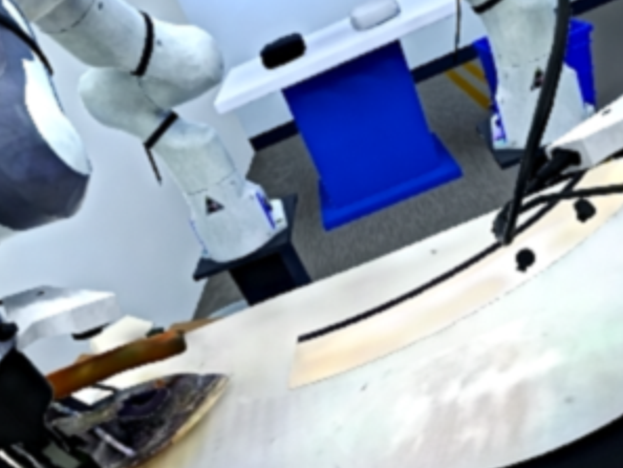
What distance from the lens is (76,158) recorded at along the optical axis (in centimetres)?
45.5

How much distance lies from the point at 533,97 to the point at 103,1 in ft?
2.197

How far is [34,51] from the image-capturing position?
0.528 meters

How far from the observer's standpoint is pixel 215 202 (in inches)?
43.24

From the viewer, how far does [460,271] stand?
2.542 ft

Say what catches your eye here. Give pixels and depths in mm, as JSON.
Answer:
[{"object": "clothes iron", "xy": [137, 435], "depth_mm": 727}]

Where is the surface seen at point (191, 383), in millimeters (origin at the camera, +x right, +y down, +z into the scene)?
(-152, 197, 763)

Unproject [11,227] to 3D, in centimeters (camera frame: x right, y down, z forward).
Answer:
(-21.3, -0.1, 45.0)

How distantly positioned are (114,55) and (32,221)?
1.804ft

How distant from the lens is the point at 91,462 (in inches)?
16.76

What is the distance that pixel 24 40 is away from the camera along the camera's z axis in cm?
51.9

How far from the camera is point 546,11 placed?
3.047 ft

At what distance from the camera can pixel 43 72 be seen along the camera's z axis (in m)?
0.518

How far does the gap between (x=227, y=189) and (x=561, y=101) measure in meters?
0.604

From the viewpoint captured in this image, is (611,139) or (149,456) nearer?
(611,139)

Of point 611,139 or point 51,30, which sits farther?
point 51,30

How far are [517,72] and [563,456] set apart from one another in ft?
2.419

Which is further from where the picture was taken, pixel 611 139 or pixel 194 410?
pixel 194 410
